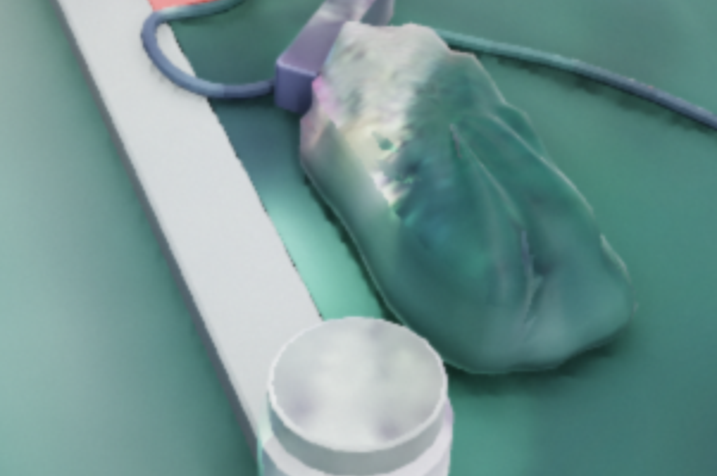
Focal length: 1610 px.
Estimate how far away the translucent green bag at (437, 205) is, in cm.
56.9
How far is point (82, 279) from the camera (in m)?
0.564
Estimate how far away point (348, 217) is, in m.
0.563
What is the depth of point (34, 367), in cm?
53.2
